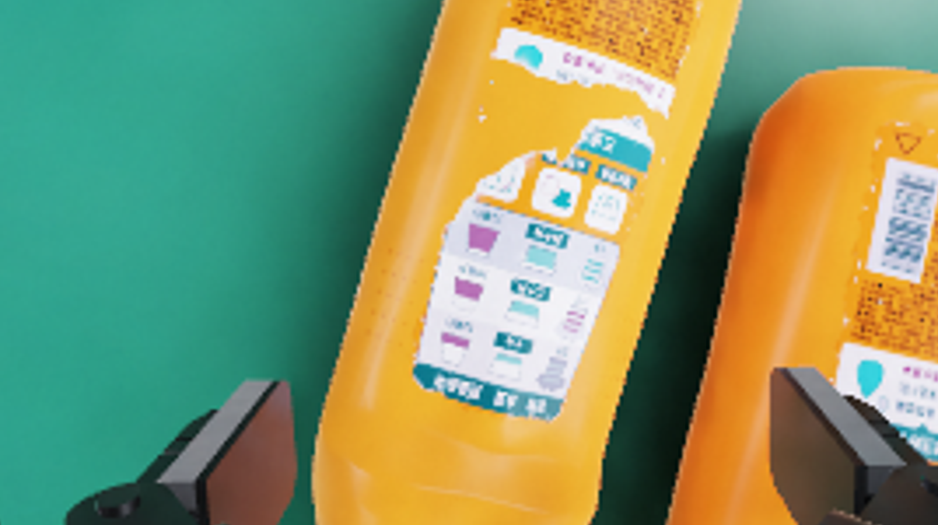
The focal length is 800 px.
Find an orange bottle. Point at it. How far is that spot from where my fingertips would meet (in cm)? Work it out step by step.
Where the fingertips would meet: pixel (530, 410), depth ≈ 15.0 cm
Orange bottle: pixel (449, 327), depth ≈ 21.0 cm
Ahead = object depth - fingertip depth = 21.0 - 15.0 = 6.0 cm
Right of the fingertips ≈ -2.0 cm
Down from the fingertips ≈ -0.5 cm
Distance = √(ahead² + right² + down²) = √(6.0² + (-2.0)² + (-0.5)²) = 6.3 cm
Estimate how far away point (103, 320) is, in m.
0.25
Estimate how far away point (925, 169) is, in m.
0.23
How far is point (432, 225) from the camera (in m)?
0.21
